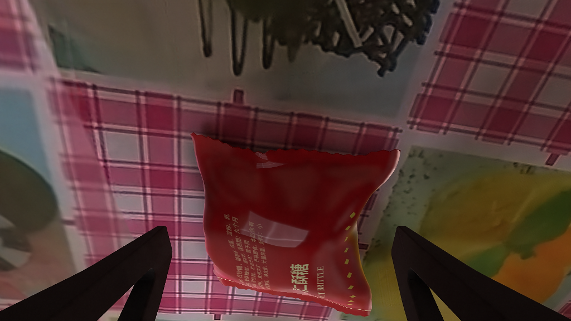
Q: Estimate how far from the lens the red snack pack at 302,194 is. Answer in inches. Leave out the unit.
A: 3.9
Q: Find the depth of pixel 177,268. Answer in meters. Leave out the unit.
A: 0.148
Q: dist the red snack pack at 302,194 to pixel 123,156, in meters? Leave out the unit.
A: 0.070
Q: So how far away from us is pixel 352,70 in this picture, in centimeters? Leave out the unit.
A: 10.4
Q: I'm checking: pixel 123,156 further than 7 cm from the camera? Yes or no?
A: yes
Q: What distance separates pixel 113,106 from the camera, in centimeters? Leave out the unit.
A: 10.4
